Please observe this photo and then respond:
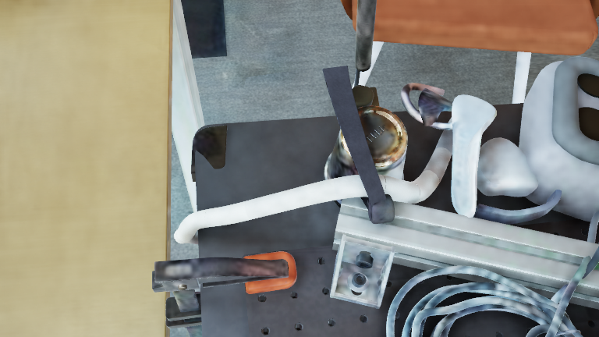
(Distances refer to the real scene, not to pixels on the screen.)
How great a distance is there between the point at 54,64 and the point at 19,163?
0.142 metres

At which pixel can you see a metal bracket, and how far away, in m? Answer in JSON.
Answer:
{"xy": [352, 270], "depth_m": 0.450}

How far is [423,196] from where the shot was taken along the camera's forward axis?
463 mm

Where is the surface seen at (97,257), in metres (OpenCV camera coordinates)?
(-0.204, 0.091, 0.579)

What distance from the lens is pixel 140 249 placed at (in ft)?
1.919

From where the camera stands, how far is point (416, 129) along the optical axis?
1.802 feet

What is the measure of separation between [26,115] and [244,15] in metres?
1.179

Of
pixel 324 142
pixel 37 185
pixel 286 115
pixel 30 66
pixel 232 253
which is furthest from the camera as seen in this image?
pixel 286 115

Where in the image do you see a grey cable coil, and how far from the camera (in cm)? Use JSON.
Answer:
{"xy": [556, 315], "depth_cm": 41.1}

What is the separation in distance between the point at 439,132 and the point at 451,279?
153mm

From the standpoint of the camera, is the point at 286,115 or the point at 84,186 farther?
the point at 286,115

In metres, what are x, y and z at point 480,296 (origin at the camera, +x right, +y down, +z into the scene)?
(0.144, 0.101, 0.454)

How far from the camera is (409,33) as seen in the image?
3.810 feet

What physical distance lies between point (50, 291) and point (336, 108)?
0.340m

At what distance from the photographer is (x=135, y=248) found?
58.5 cm

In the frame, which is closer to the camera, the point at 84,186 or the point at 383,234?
the point at 383,234

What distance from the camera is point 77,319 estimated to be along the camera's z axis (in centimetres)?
54.7

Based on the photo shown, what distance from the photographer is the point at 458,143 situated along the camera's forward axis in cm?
46.7

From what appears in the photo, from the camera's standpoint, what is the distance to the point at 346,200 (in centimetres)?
44.7
